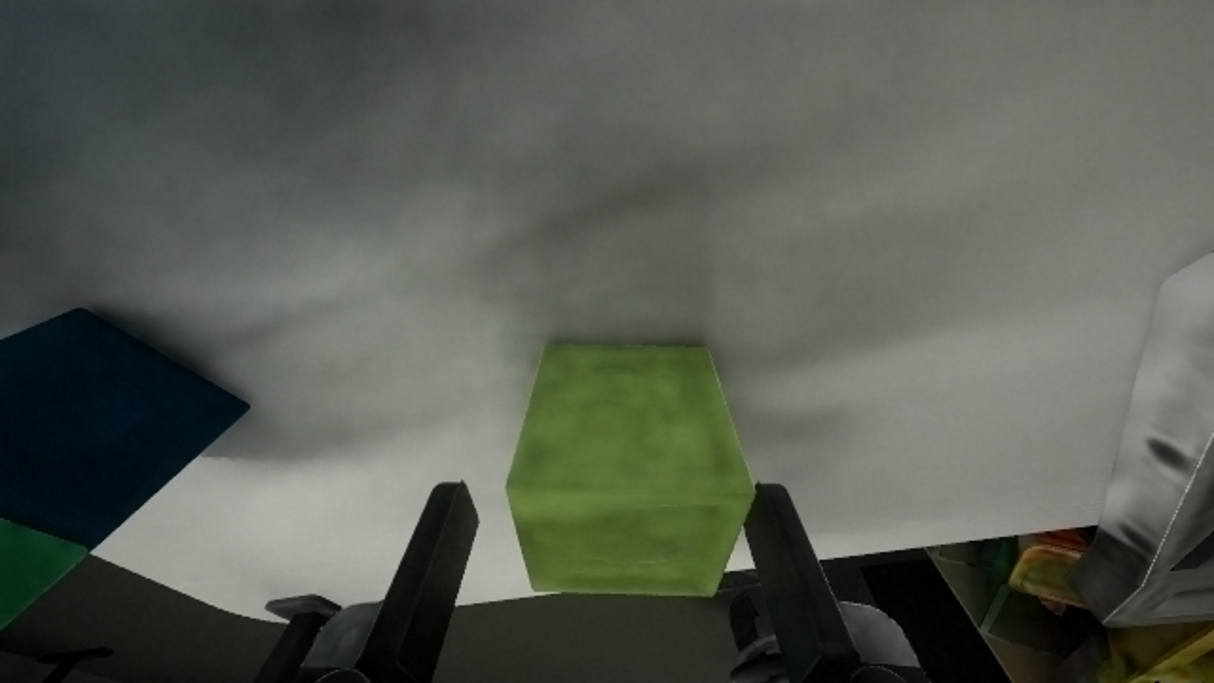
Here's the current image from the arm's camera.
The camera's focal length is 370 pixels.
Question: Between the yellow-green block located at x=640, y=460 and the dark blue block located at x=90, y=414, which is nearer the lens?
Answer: Pretty sure it's the yellow-green block.

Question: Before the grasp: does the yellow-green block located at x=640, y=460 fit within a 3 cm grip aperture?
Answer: no

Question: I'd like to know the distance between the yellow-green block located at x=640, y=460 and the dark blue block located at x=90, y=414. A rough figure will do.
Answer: About 6 in.

